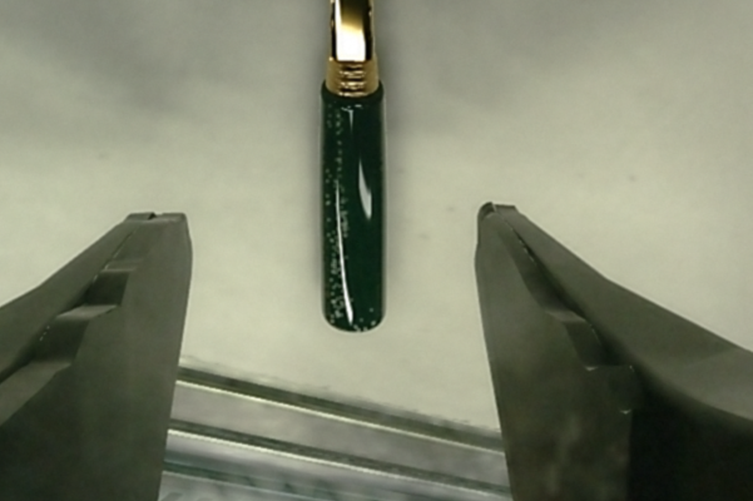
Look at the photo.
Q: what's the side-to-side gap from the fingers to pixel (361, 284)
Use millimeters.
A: right 6 millimetres
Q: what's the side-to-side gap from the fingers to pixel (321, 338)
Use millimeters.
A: left 3 millimetres
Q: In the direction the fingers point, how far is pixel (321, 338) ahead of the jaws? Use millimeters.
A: around 19 millimetres
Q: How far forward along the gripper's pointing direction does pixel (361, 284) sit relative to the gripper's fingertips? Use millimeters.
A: around 10 millimetres
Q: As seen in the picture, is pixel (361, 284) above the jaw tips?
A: no
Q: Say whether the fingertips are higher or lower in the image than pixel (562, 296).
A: higher
